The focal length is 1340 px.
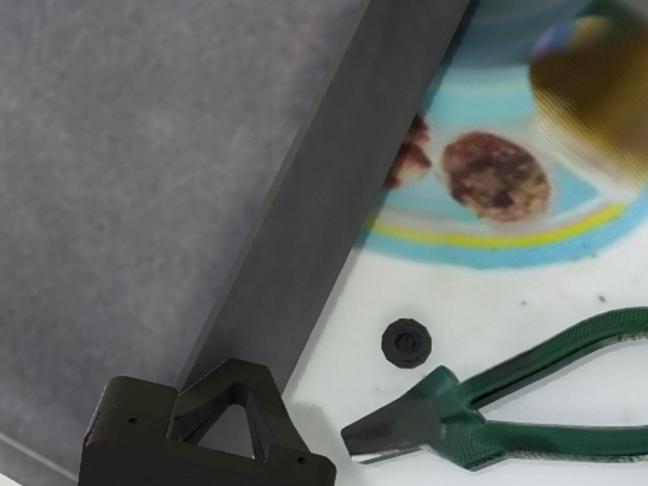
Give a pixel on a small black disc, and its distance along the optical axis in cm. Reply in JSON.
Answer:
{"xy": [413, 339], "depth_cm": 50.7}

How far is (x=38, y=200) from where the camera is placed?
0.461m

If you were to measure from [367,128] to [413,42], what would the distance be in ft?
0.120

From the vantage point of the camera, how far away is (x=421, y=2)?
48.0cm

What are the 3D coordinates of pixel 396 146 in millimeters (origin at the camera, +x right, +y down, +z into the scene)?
(28, -37, 513)

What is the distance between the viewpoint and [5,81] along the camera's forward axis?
1.562 feet

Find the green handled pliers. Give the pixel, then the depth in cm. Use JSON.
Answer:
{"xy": [453, 426], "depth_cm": 48.2}

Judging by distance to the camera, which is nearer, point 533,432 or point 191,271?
point 191,271

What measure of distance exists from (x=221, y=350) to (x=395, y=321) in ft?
0.285

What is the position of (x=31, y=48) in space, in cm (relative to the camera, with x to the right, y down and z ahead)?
(-10.4, -6.9, 47.6)

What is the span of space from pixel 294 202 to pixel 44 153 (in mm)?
90

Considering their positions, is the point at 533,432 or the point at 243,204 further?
the point at 533,432

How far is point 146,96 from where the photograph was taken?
457 mm

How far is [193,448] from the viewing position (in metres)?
0.345

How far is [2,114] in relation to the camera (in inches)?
18.63

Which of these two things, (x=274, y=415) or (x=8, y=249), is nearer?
(x=274, y=415)

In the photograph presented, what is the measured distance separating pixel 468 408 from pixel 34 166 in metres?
0.175

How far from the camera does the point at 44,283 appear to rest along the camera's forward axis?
45.2cm

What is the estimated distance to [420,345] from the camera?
50.2 cm
